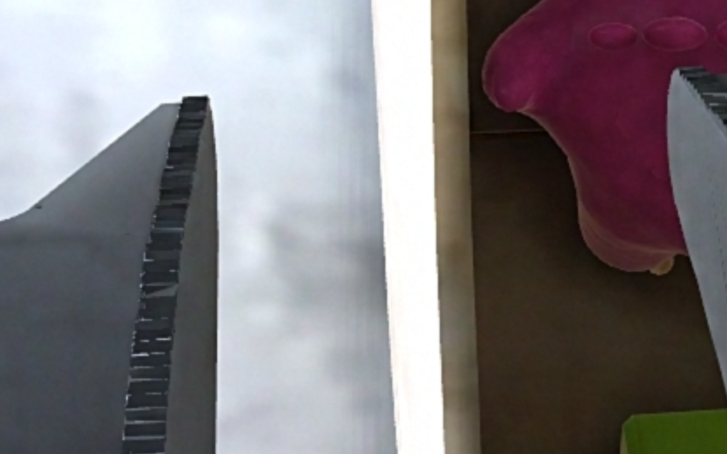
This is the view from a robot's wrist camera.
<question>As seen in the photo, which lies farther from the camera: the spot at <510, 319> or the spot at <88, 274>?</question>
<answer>spot at <510, 319></answer>
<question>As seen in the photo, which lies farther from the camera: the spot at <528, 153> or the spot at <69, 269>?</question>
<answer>spot at <528, 153></answer>
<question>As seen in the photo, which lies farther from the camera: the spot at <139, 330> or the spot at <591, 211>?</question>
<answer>spot at <591, 211></answer>
